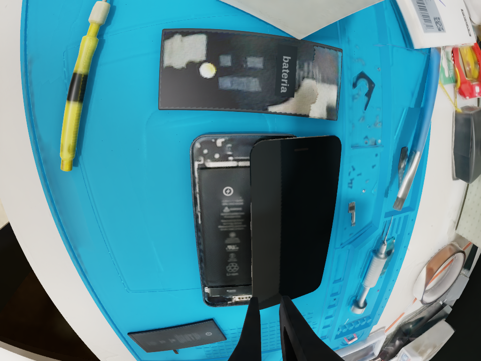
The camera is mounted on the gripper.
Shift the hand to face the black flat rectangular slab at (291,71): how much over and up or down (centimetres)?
Right: 1.5 cm, then up: 10.5 cm
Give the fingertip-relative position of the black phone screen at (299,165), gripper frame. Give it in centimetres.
Right: 2.1 cm, then up: 5.0 cm, then forward: 5.8 cm
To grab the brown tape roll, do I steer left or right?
Right
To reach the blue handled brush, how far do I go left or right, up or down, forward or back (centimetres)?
Right: 11.8 cm, then up: 10.7 cm, then forward: 6.4 cm
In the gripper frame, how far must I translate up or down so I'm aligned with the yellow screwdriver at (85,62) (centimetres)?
Up: 11.8 cm
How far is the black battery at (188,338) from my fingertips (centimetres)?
14.1 cm
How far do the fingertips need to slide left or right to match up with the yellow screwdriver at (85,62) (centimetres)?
Left: 10.1 cm
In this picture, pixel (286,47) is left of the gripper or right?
Right
